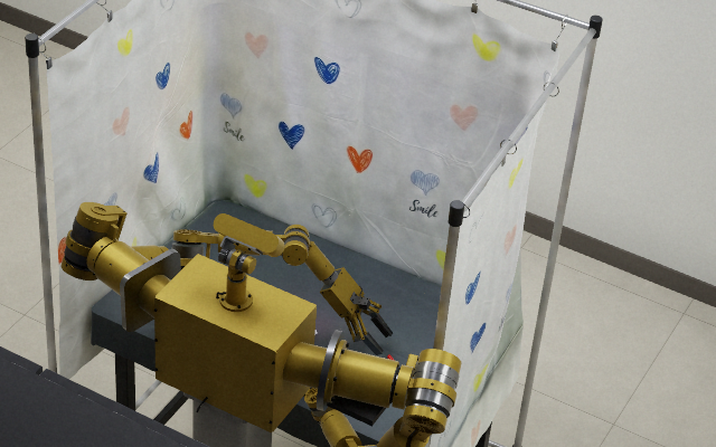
- I'd like the distance from the camera to the point at (591, 250). Roughly is fine. Reply in plain English.
- The point at (591, 250) has a depth from the camera of 6.0 metres.
- What depth does the camera see the point at (555, 320) at? Roughly is fine. Reply in plain English.
- The distance from the camera to the point at (555, 320) is 5.8 metres.
- i need the depth for the point at (246, 317)
Roughly is fine. Reply in plain English.
- From the look of it, the point at (246, 317) is 3.7 metres from the camera.
- How far into the scene is the point at (590, 27), counting from the camera? Roughly is fine. Reply in plain English.
- The range from the camera to the point at (590, 27) is 4.1 metres.
- How much distance separates the camera from the point at (160, 310)? Roughly is fine. Reply in plain English.
- The point at (160, 310) is at a depth of 3.8 metres.
